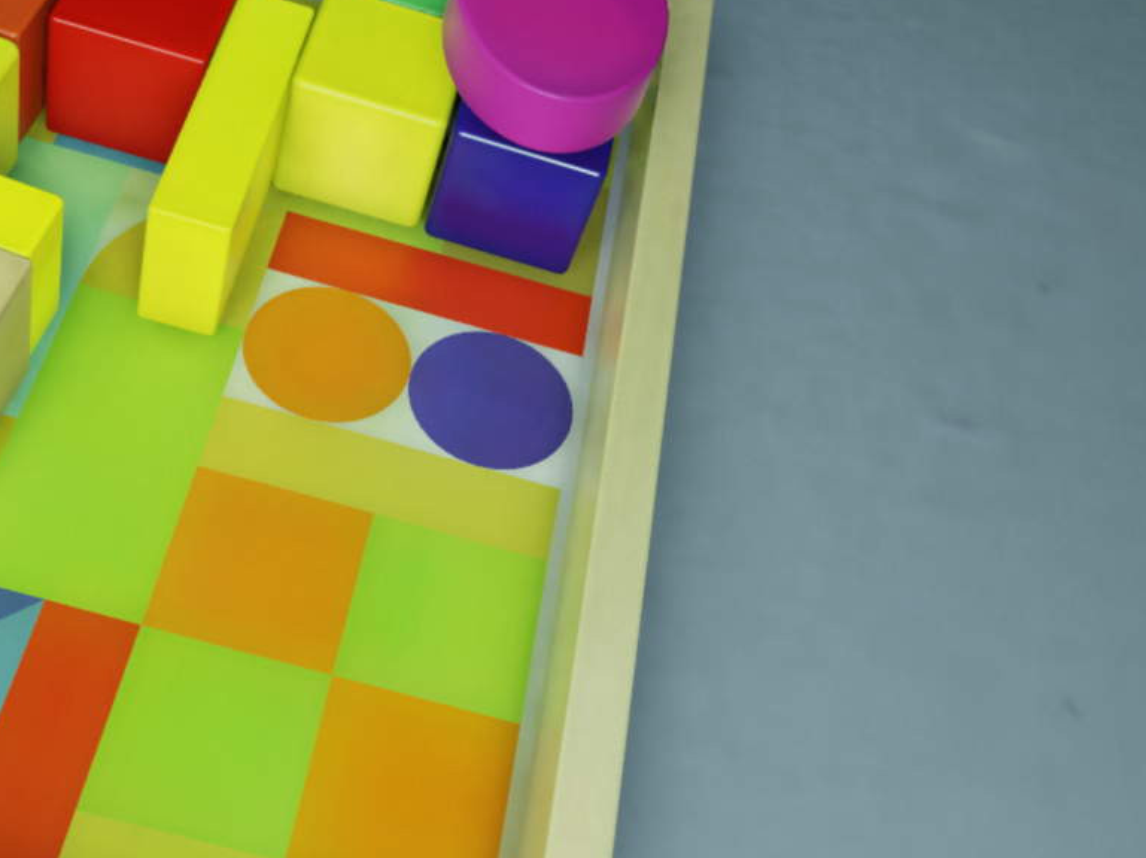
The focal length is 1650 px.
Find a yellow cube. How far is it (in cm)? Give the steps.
Position in the image: (347, 124)
Edge pixels: (338, 206), (398, 4)
Apparent span = √((398 − 338)² + (206 − 4)²) = 211 px
Real span ≈ 4.0 cm
Distance = focal length × real span / apparent span = 1650 × 4.0 / 211 = 31.3 cm
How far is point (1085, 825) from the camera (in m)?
0.280
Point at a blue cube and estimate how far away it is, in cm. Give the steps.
Position in the image: (511, 221)
Edge pixels: (442, 164), (593, 207)
Apparent span = √((593 − 442)² + (207 − 164)²) = 157 px
Real span ≈ 2.9 cm
Distance = focal length × real span / apparent span = 1650 × 2.9 / 157 = 30.5 cm
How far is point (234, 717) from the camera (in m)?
0.249
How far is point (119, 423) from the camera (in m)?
0.277
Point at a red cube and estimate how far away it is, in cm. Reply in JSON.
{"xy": [148, 20], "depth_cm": 29.7}
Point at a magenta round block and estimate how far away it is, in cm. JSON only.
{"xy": [573, 75], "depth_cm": 29.3}
